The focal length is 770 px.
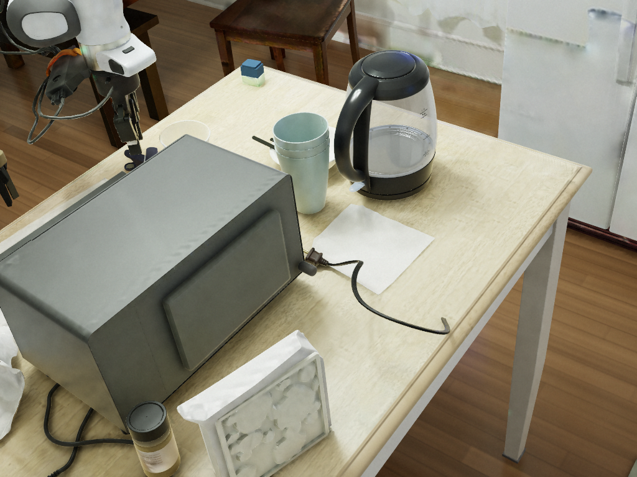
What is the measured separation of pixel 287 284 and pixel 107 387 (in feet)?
1.09

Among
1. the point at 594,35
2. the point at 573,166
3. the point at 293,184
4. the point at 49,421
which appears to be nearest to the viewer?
the point at 49,421

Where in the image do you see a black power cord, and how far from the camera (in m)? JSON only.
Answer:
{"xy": [104, 441], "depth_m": 0.986}

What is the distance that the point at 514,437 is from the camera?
1.84 m

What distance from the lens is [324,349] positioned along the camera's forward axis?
107.5cm

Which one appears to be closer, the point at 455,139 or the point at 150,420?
the point at 150,420

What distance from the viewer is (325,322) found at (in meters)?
1.11

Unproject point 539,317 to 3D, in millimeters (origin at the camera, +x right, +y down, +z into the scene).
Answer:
(441, 157, 1526)

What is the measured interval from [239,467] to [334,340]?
0.26 meters

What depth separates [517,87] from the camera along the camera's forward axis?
2.24 m

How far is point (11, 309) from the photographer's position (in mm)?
969

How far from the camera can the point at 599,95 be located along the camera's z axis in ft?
6.85

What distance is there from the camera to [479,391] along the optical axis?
207.3 centimetres

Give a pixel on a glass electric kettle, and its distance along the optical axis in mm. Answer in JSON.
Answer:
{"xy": [393, 151], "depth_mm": 1227}

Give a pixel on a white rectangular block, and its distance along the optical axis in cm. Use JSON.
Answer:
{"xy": [273, 440], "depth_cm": 90.5}

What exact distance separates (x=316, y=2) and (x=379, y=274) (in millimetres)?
1992

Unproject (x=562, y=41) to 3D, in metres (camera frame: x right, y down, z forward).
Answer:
(0.656, -0.532, 2.063)

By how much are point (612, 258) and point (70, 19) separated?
1828 millimetres

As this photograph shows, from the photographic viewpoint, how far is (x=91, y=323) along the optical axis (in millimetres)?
861

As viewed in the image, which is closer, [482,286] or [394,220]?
[482,286]

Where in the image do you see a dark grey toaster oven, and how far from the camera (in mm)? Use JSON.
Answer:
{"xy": [109, 281], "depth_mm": 912}
